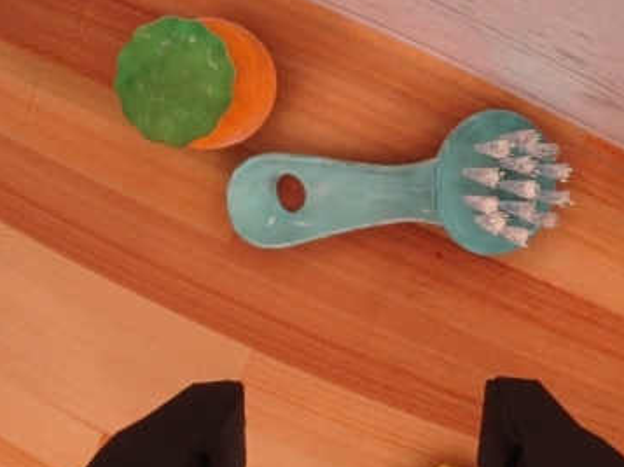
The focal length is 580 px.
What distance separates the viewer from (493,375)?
17.9cm

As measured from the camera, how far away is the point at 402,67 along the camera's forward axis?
16.3 centimetres

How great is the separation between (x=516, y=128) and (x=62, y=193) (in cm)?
14.5

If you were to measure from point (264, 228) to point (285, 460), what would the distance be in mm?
84

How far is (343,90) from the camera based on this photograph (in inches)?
6.55

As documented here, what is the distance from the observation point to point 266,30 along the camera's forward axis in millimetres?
165

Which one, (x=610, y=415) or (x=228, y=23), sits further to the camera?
(x=610, y=415)

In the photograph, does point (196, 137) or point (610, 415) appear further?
point (610, 415)

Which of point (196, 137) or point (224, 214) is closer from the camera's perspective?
point (196, 137)

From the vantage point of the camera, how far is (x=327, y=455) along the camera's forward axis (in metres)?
0.19

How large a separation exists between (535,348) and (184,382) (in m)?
0.12

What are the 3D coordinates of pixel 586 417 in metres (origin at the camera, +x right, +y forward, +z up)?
(0.094, 0.179, -0.065)

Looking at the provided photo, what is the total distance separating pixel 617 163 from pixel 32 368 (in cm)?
21.5

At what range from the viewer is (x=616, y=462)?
0.08m

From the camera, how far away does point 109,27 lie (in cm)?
17.0

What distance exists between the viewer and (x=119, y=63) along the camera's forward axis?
12.9 centimetres

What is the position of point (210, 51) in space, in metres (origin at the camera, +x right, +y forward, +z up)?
(-0.023, 0.125, 0.041)
